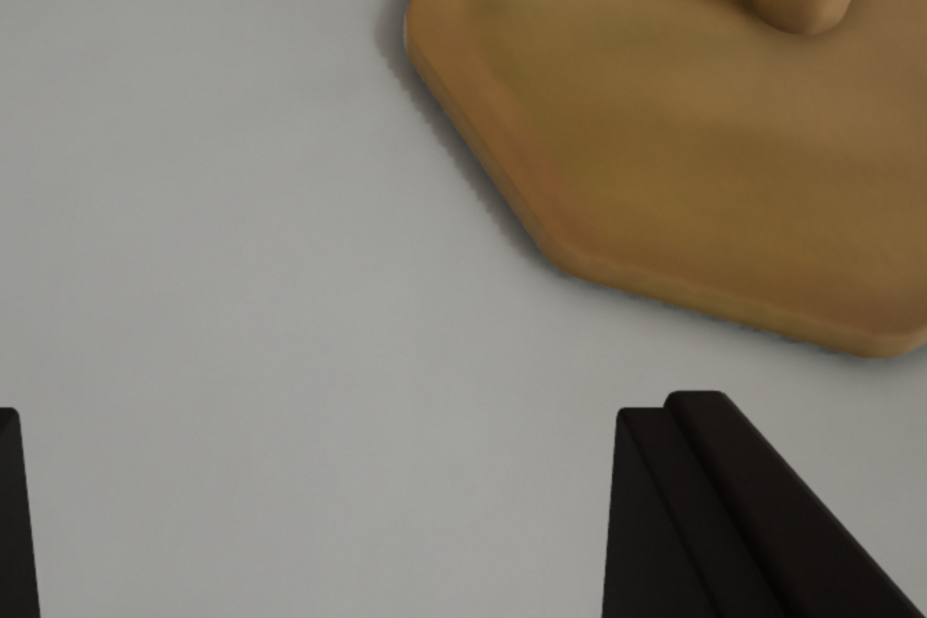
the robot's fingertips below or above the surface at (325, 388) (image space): below
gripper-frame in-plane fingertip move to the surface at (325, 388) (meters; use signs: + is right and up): [-0.005, -0.047]
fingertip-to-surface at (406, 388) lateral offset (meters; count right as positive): +0.010
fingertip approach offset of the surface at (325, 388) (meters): 0.163
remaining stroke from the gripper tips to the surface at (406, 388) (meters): 0.163
